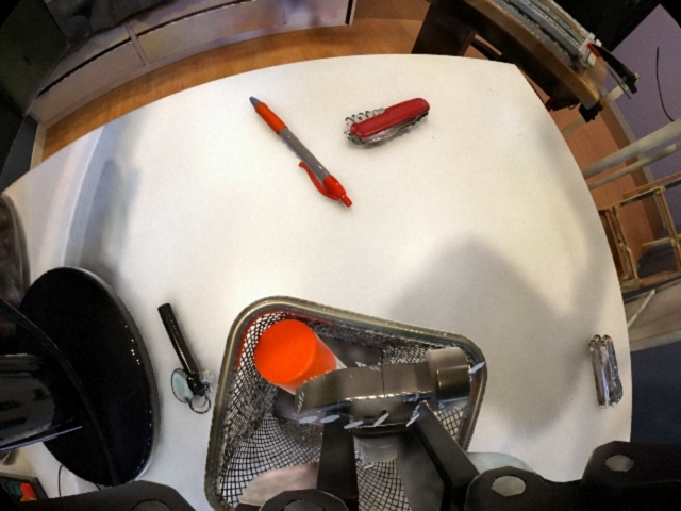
Let me know the depth of point (x=333, y=278). I need it in m. Format: JSON
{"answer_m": 0.207}
Which is nearer to us in this shot, point (x=361, y=379) or the mesh container at (x=375, y=330)? Format: JSON
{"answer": "point (x=361, y=379)"}
How long would a straight line from the red pocket knife at (x=417, y=113) to the black cable at (x=31, y=325) be (m)? Format: JSON
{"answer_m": 0.359}
Estimate the camera's range to the black cable at (x=31, y=325). I need it in m. Format: JSON
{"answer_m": 0.105}
0.14 m: is the red pocket knife at (x=417, y=113) farther than that from the camera? Format: JSON
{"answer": true}
Point (x=226, y=60) nearer to the lens than the hammer multitool at (x=414, y=386)? Format: JSON
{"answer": false}
Point (x=266, y=363) is how far from the camera (m)? Format: JSON
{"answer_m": 0.100}
Estimate depth: point (x=231, y=83). I need it in m. Format: JSON
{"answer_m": 0.236}
